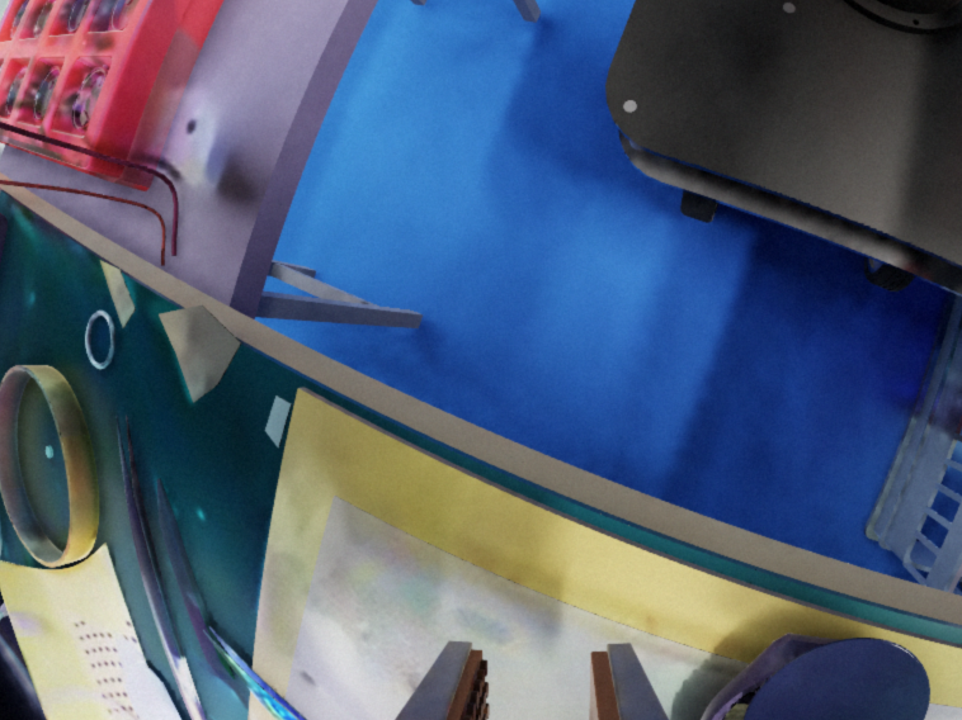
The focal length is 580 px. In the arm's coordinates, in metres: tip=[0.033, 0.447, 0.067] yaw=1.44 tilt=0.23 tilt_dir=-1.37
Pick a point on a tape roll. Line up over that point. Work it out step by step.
Tape roll: pixel (6, 450)
Spot straight below the gripper: (573, 626)
Gap right in the picture ~ -0.267 m
Gap up in the picture ~ 0.009 m
Picture right, in the arm's axes = (cos(yaw), sin(yaw)) = (cos(1.44), sin(1.44)) = (0.130, 0.991)
Picture up, in the arm's axes = (-sin(yaw), cos(yaw)) = (-0.991, 0.130)
Move = gap right * picture right + gap up * picture up = -0.267 * (0.130, 0.991) + 0.009 * (-0.991, 0.130) = (-0.044, -0.263) m
Target = tip + move = (0.033, 0.447) + (-0.044, -0.263) = (-0.011, 0.184) m
Distance to move = sqrt((-0.044)**2 + (-0.263)**2) = 0.267 m
Lined up to begin with (within 0.02 m)? 0.267 >= 0.02, so no
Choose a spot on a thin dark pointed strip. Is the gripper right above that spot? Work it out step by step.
Thin dark pointed strip: pixel (220, 664)
Spot straight below the gripper: (573, 626)
Gap right in the picture ~ -0.119 m
Gap up in the picture ~ -0.044 m
Picture right, in the arm's axes = (cos(yaw), sin(yaw)) = (cos(1.44), sin(1.44)) = (0.130, 0.991)
Picture up, in the arm's axes = (-sin(yaw), cos(yaw)) = (-0.991, 0.130)
Move = gap right * picture right + gap up * picture up = -0.119 * (0.130, 0.991) + (-0.044) * (-0.991, 0.130) = (0.028, -0.124) m
Target = tip + move = (0.033, 0.447) + (0.028, -0.124) = (0.061, 0.323) m
Distance to move = sqrt(0.028**2 + (-0.124)**2) = 0.127 m
Lined up (within 0.02 m)? 0.127 >= 0.02, so no
